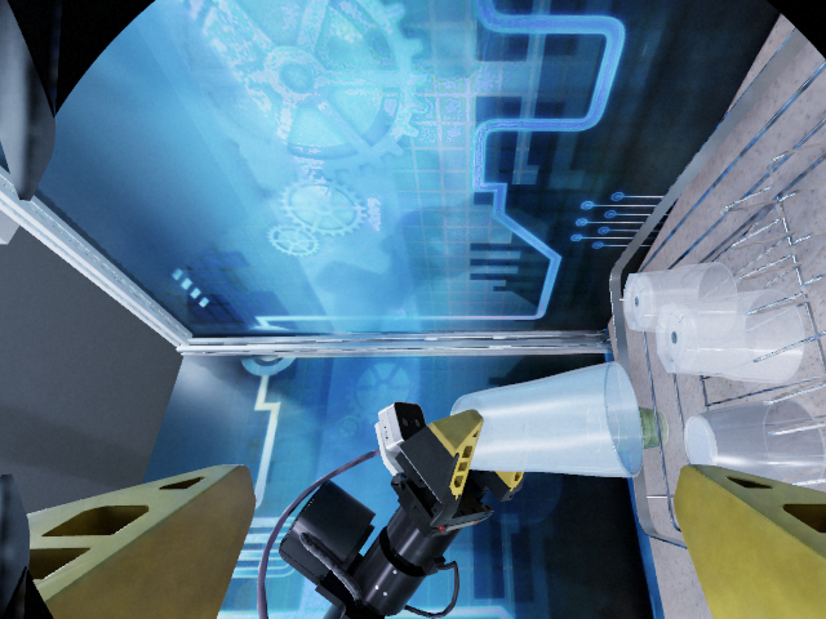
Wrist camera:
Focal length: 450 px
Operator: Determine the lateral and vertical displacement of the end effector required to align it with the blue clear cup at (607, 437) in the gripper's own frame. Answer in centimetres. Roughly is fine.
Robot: Aligning the claw with the blue clear cup at (607, 437) in the tool frame takes 9 cm to the right and 12 cm down.
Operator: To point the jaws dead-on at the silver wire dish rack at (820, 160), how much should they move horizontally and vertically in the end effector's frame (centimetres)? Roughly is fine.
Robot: It's 27 cm to the right and 5 cm up in the gripper's frame.
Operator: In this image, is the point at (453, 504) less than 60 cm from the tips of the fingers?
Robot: yep
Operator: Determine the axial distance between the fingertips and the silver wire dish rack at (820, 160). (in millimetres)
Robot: Around 289 mm forward.
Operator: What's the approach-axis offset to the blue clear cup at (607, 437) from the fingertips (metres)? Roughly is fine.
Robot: Still 0.17 m.
